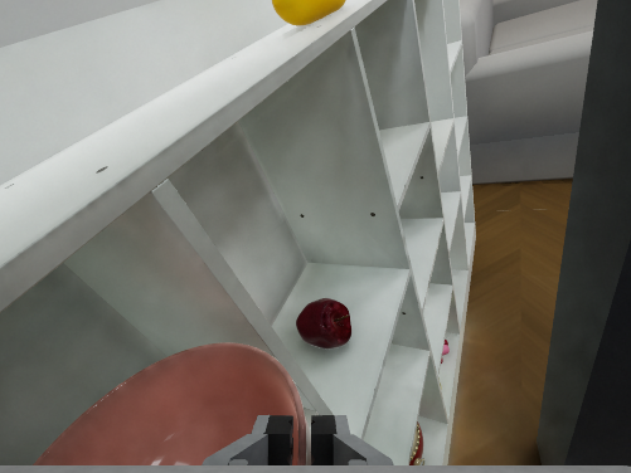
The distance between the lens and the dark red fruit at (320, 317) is 43.4 cm.
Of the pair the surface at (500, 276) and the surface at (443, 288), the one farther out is the surface at (500, 276).
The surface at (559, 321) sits 51.1 cm from the camera.
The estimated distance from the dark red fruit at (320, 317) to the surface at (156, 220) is 30.6 cm.
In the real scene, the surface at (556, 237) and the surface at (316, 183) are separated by 128.0 cm, point to point.
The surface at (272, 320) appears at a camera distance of 54.2 cm.
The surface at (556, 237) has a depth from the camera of 131.7 cm.
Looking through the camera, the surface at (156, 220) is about 16.4 cm away.
